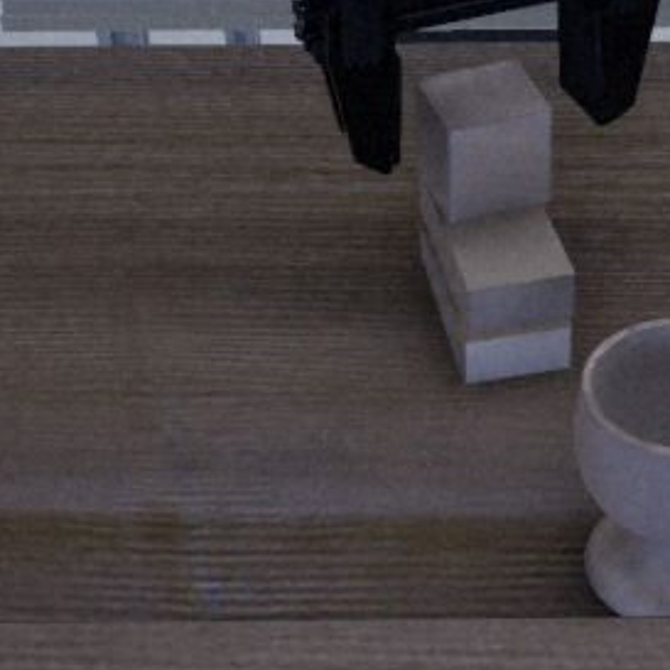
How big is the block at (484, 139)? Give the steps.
Actual size ≈ 4.1 cm
Opposite edges: (470, 68), (499, 213)
Size in the image = √((499 − 470)² + (213 − 68)²) = 148 px
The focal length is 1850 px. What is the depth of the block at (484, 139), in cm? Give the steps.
Depth = focal length × actual size ÷ size in the image = 1850 × 4.1 ÷ 148 = 51.2 cm
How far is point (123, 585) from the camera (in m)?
0.443
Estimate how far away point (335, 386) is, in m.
0.498
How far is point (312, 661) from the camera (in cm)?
24.6
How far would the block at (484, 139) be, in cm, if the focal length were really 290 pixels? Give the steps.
Depth = focal length × actual size ÷ size in the image = 290 × 4.1 ÷ 148 = 8.0 cm
